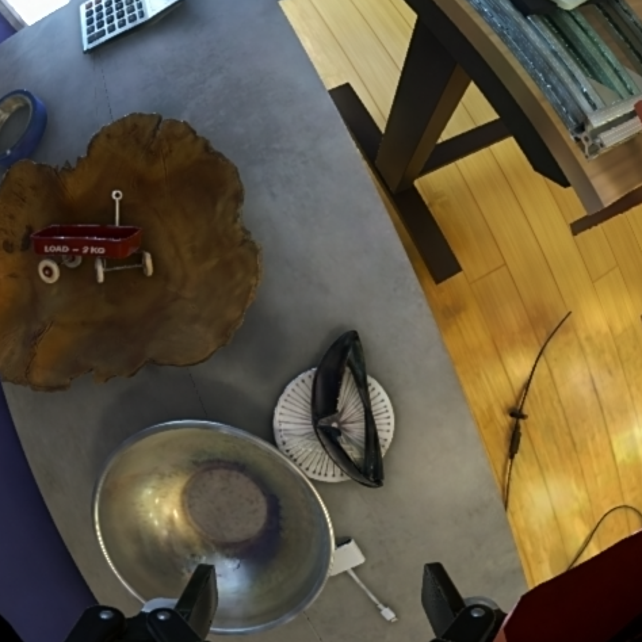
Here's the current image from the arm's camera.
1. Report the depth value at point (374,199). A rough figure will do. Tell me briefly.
In camera coordinates, point (374,199) has a depth of 14 in.
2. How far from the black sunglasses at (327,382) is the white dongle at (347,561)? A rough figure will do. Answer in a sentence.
Taking depth into account, the white dongle at (347,561) and the black sunglasses at (327,382) are 7 in apart.
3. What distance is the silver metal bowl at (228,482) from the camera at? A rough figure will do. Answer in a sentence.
Relative to the camera, the silver metal bowl at (228,482) sits at a depth of 14 in.
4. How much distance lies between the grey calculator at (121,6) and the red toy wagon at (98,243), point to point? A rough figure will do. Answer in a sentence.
The distance of the grey calculator at (121,6) from the red toy wagon at (98,243) is about 13 in.
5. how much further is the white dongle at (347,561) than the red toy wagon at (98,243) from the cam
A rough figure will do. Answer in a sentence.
From the camera, the white dongle at (347,561) is more distant than the red toy wagon at (98,243) by 2 in.
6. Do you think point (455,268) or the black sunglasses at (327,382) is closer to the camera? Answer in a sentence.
In the comparison between point (455,268) and the black sunglasses at (327,382), the closer to the camera is the black sunglasses at (327,382).
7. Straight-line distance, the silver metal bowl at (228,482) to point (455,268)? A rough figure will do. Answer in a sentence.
In the real scene, the silver metal bowl at (228,482) and point (455,268) are separated by 32 in, point to point.
